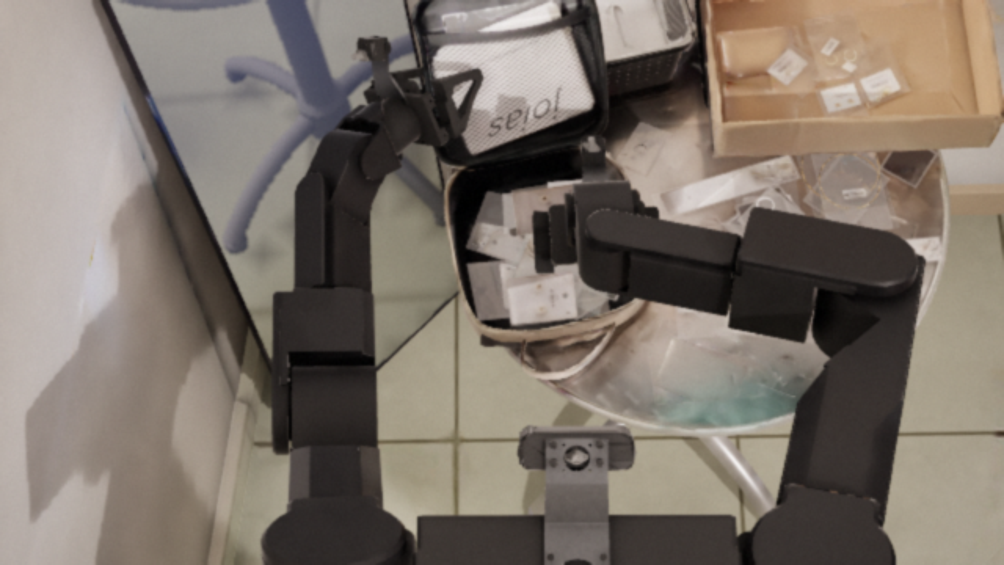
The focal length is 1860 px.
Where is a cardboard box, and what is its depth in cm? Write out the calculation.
Pixel: (753, 102)
Opposite edges: (705, 79), (999, 69)
Span in pixels = sqrt((999 - 705)^2 + (79 - 69)^2) = 294 px
Real span ≈ 33.2 cm
Distance = focal length * real span / span in pixels = 1860 * 33.2 / 294 = 210.0 cm
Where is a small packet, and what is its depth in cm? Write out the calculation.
Pixel: (802, 68)
Opposite edges: (776, 56), (816, 84)
Span in pixels = sqrt((816 - 776)^2 + (84 - 56)^2) = 49 px
Real span ≈ 5.8 cm
Distance = focal length * real span / span in pixels = 1860 * 5.8 / 49 = 220.2 cm
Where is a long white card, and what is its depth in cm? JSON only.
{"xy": [700, 198], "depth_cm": 223.2}
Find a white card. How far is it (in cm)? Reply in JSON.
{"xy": [749, 185], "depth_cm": 223.7}
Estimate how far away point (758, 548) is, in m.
1.51
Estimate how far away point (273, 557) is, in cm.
150.0
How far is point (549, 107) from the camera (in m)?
2.15
